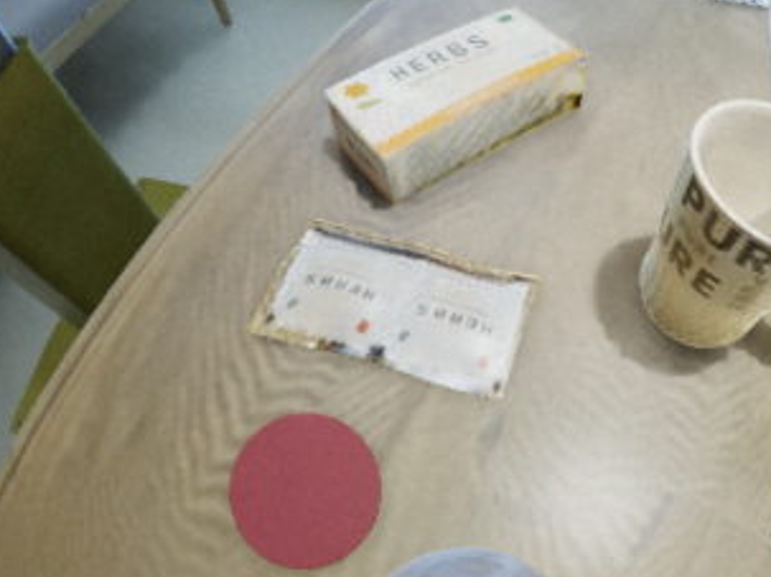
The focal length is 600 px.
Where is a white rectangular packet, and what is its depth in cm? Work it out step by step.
Pixel: (400, 316)
Opposite edges: (277, 272), (518, 339)
Span in pixels = sqrt((518 - 277)**2 + (339 - 272)**2) = 250 px
Actual span ~ 15.6 cm
Depth = focal length * actual span / span in pixels = 600 * 15.6 / 250 = 37.4 cm
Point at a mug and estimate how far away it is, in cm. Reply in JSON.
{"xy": [703, 222], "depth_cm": 24.8}
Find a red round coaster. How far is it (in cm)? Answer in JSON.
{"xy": [278, 484], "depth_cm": 32.0}
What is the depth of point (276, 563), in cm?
30.6
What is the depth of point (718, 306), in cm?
28.7
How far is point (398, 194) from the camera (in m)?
0.372
